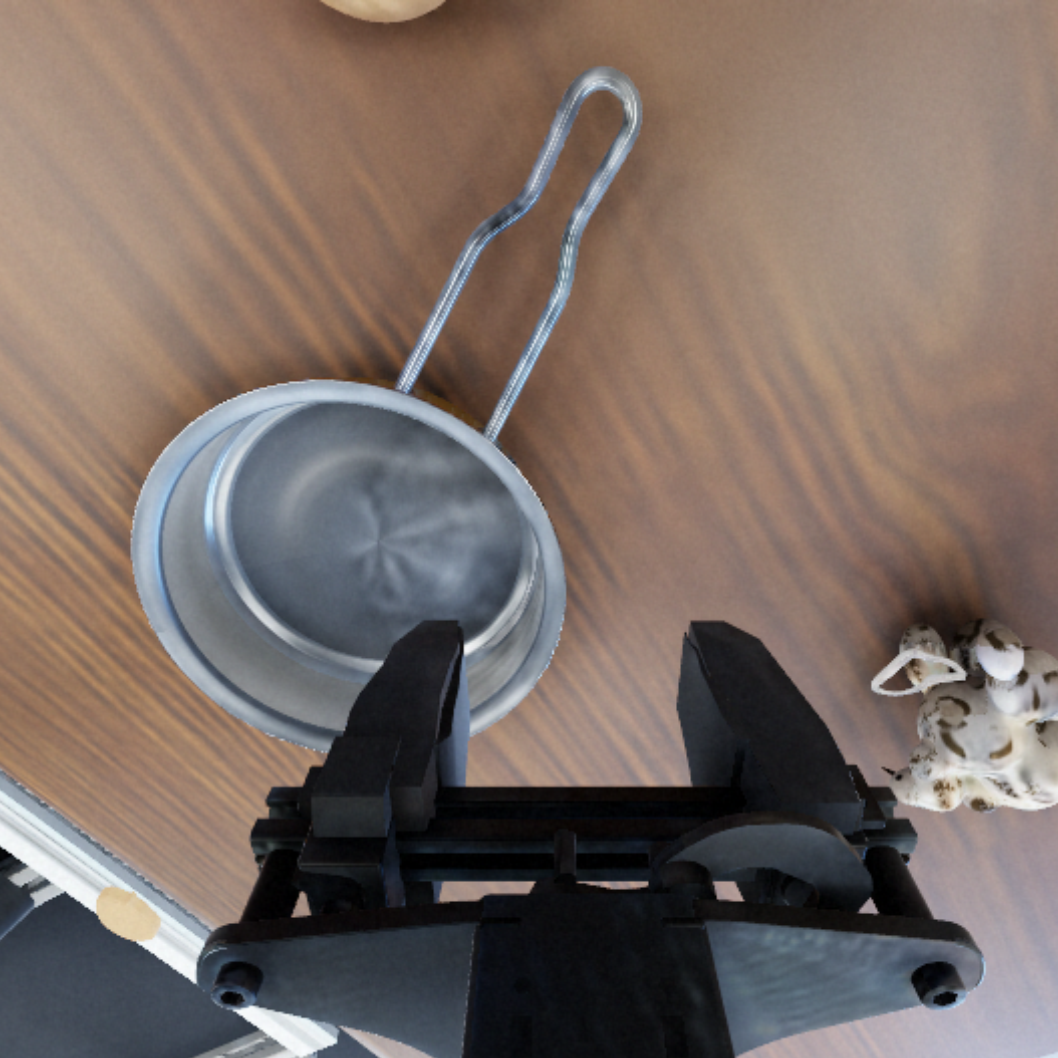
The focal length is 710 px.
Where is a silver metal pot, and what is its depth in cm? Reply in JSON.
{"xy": [272, 631], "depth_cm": 20.2}
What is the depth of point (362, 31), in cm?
14.0
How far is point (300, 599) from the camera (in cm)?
19.9
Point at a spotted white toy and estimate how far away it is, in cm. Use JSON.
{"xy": [998, 755], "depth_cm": 18.3}
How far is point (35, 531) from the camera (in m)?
0.190
